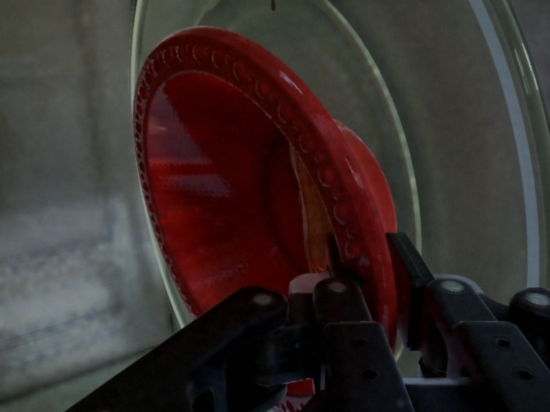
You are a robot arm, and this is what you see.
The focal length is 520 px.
In this picture, how far from the camera is the spot at (372,222)? Answer in cm. Leave out the unit.
13.1
In this picture, how far from the camera is the spot at (40,223)? Answer in cm. Leave out the unit.
44.9
In this picture, how far from the camera is the spot at (354,287)? Answer in cm. Leave out the unit.
12.6
In this picture, how far from the camera is the spot at (87,337)? Answer in cm. Leave out the unit.
48.9
